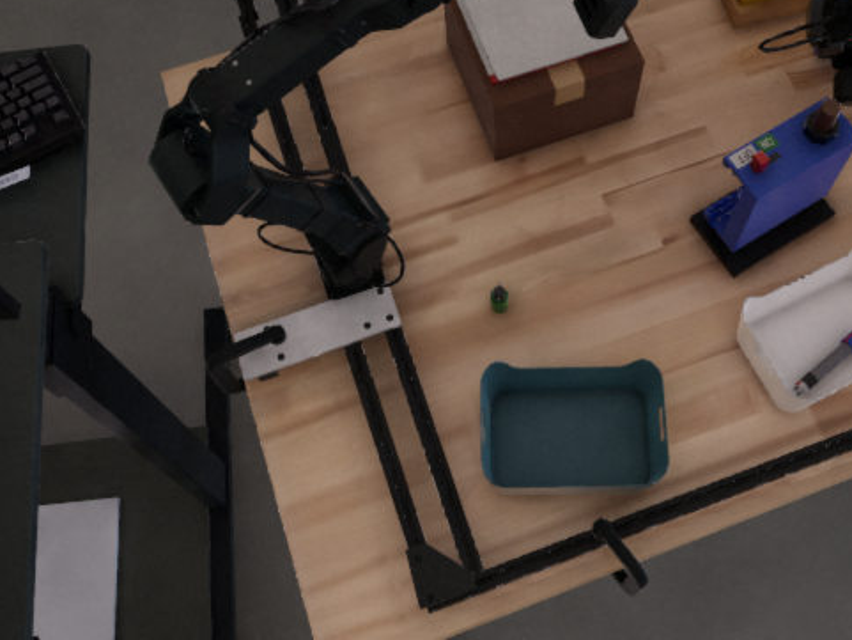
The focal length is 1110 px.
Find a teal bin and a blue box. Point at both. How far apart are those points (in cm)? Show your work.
Teal bin: at (603, 424), depth ≈ 123.5 cm
Blue box: at (757, 217), depth ≈ 121.3 cm
Difference in the image plane ≈ 28.4 cm
Depth difference = 123.5 - 121.3 = 2.2 cm
Straight-line distance = √(difference in the image plane² + depth difference²) = √(28.4² + 2.2²) = 28.5 cm
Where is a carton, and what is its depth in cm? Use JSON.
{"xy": [615, 89], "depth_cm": 131.2}
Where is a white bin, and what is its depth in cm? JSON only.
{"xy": [821, 312], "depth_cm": 128.8}
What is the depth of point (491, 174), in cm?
136.0
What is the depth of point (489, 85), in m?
1.263
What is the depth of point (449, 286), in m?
1.302
